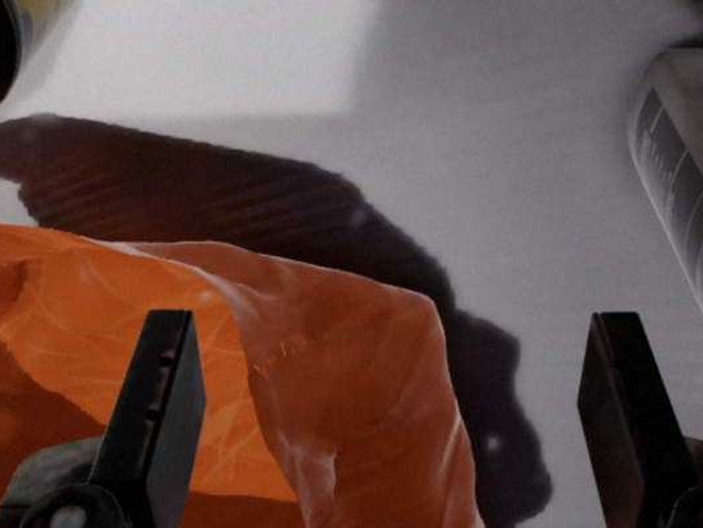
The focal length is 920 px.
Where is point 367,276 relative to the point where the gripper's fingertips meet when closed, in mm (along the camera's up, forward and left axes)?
(7, 179, 1)

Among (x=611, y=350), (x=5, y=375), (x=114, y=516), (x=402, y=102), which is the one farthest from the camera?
(x=5, y=375)

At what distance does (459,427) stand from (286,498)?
0.097 metres

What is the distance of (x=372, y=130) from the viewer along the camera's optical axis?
0.302 m

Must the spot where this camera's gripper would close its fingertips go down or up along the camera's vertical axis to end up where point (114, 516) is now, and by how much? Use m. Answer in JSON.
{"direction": "down", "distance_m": 0.018}

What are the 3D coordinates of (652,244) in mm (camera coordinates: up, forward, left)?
(7, 326, -107)

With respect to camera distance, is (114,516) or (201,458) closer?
(114,516)

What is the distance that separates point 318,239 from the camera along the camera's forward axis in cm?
32.8

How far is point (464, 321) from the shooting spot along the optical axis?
1.144ft

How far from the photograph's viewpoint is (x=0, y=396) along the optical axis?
0.374 m

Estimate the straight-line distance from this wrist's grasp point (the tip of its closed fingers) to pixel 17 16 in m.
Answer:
0.111

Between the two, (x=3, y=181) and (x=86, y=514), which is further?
(x=3, y=181)

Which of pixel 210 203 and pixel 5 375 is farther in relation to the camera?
pixel 5 375

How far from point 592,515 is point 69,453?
334 millimetres

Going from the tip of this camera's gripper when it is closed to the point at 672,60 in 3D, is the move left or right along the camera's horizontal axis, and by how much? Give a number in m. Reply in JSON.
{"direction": "right", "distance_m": 0.089}

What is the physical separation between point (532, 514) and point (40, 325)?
8.91 inches

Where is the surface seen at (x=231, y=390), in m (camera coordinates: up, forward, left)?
(-0.050, 0.371, 0.048)

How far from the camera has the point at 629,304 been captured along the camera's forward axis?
1.122 ft

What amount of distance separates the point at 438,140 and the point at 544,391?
0.402 ft

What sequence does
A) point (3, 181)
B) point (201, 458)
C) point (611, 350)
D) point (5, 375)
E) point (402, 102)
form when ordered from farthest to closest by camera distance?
point (201, 458) > point (5, 375) > point (3, 181) > point (402, 102) > point (611, 350)

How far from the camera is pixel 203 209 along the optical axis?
1.056 ft

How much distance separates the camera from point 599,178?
0.311 m

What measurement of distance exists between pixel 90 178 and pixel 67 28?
0.053 meters

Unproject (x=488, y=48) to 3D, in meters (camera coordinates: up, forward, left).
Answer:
(0.067, 0.285, -0.042)

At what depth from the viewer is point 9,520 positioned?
11.7 centimetres

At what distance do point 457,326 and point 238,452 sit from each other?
11.2cm

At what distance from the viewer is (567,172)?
1.016 ft
